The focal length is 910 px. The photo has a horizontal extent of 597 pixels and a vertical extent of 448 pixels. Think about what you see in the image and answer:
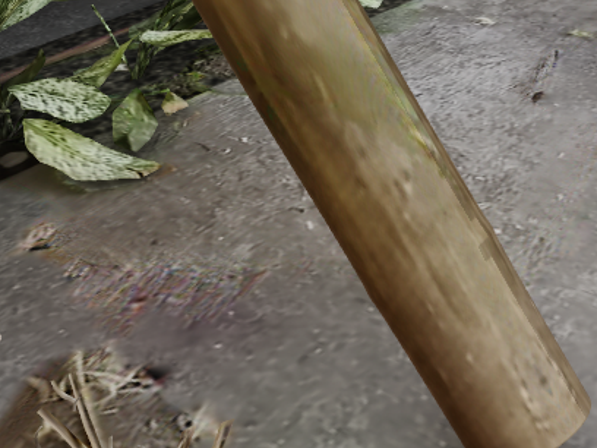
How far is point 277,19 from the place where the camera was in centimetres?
50.7

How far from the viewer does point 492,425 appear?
21.10 inches

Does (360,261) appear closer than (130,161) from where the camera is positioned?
Yes

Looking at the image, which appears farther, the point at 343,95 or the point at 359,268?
the point at 359,268

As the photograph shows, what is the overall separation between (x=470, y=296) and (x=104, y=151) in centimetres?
53.0

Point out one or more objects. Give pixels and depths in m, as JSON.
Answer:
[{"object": "long yellowish-brown pole", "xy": [372, 126], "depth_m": 0.513}]

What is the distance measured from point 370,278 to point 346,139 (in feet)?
0.28

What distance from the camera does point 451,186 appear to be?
1.736 feet

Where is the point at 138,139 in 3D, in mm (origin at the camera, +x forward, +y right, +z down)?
(963, -162, -86)

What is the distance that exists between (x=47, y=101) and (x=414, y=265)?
549mm

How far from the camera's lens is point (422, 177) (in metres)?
0.52

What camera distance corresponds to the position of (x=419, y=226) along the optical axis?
1.699 feet

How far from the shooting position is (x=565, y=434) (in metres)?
0.53

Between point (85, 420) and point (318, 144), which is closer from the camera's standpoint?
point (318, 144)

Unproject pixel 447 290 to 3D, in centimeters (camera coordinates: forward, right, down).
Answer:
(52.1, 8.6, 3.8)

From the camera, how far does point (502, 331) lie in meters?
0.53

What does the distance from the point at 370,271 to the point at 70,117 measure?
0.49 meters

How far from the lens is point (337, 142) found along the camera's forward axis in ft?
1.69
